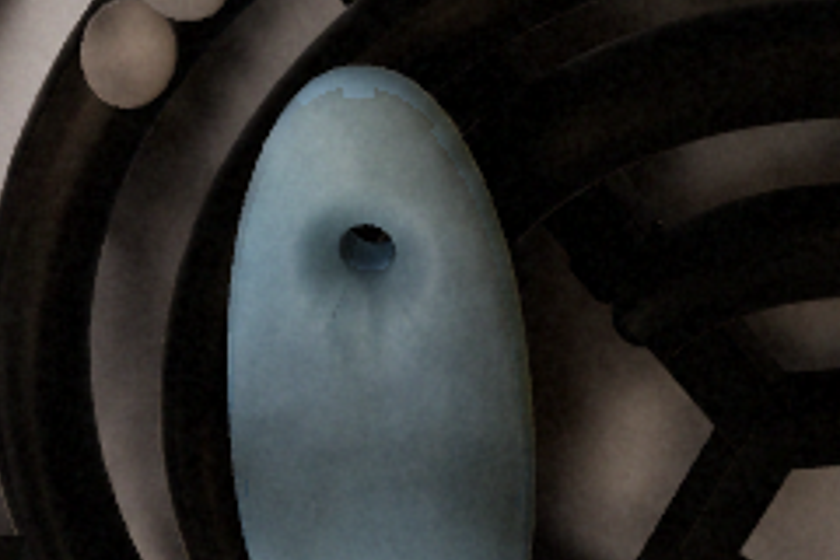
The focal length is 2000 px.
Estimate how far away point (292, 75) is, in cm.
11.7
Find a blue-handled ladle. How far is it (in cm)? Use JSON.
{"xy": [379, 418], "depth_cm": 12.0}
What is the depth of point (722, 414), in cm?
13.7
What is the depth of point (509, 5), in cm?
11.2
